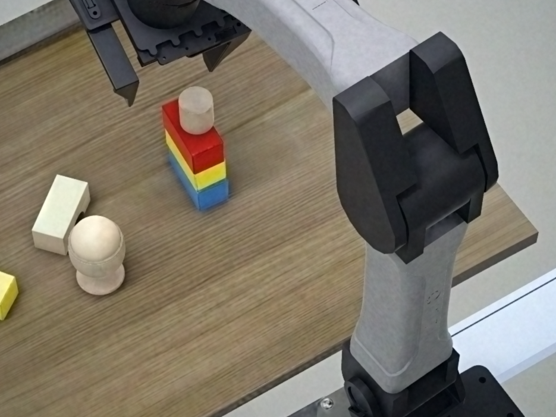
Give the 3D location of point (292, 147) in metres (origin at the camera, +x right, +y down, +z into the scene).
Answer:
(0.013, -0.056, 1.766)

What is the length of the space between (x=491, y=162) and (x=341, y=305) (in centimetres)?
40.8

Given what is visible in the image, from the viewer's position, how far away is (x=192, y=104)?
1644 mm

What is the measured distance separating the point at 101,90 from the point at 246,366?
320mm

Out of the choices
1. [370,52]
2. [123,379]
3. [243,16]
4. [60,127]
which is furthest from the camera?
[60,127]

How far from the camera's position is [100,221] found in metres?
1.63

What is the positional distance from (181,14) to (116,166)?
29.0 centimetres

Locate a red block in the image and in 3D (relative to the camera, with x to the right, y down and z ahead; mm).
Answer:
[188, 144], at (-76, -54, 1659)

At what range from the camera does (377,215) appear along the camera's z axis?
4.177 ft

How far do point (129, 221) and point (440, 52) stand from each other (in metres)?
0.54

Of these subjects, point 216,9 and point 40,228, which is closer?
point 216,9

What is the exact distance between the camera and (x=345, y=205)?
1.31m

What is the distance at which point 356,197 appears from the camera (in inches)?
50.70

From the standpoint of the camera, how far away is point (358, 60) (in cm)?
125.6

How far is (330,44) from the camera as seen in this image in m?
1.27

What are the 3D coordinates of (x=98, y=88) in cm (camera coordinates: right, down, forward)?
(-16.6, -11.1, 180.2)

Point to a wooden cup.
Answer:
(98, 273)

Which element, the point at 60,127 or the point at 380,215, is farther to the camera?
the point at 60,127

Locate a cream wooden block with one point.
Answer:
(69, 201)

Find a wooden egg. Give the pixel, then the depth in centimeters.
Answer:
[105,237], 162.6 centimeters

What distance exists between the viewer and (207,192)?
170.9cm
